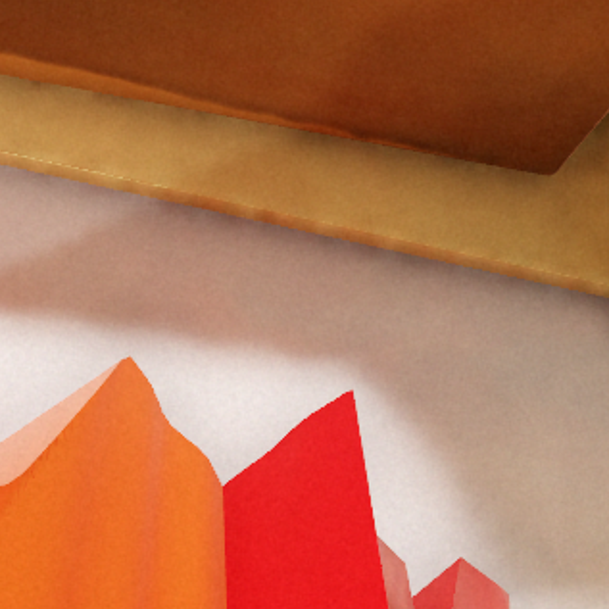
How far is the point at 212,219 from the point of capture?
0.555 feet

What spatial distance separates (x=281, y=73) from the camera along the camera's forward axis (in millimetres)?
152

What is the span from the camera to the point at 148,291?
0.164 meters

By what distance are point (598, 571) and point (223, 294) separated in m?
0.066

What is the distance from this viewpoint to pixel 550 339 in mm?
174

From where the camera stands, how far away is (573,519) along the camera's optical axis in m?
0.167

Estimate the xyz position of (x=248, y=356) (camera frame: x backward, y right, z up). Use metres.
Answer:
(-0.164, -0.008, -0.007)

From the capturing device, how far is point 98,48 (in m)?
0.151

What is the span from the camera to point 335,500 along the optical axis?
0.451 feet

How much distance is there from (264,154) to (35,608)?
0.300 ft

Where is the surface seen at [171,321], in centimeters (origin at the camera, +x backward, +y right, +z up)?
(-16.4, -1.9, -0.2)

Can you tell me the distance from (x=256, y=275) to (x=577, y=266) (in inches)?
1.87

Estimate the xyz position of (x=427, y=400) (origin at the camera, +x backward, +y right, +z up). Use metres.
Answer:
(-0.168, 0.018, -0.014)

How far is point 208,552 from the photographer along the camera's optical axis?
0.134 m

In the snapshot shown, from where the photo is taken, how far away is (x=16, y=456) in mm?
122
